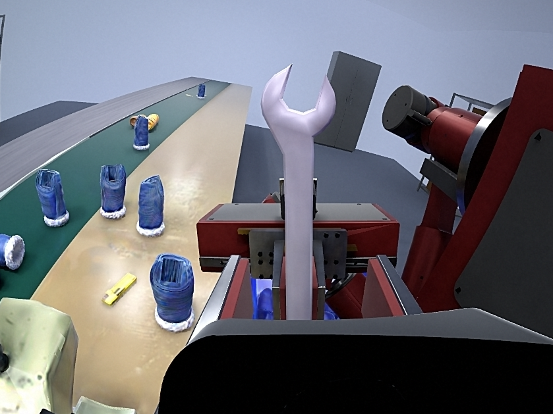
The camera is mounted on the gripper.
- depth diff pixel 79,139 - the blue hollow tube seen at 178,281: 70.6cm
- distance from the steel wrench seen at 297,124 to the yellow utility knife seen at 121,285: 53.8cm
- pixel 415,403 depth (from camera): 2.0cm
- further back: the steel wrench seen at 297,124 or the yellow utility knife seen at 121,285: the yellow utility knife
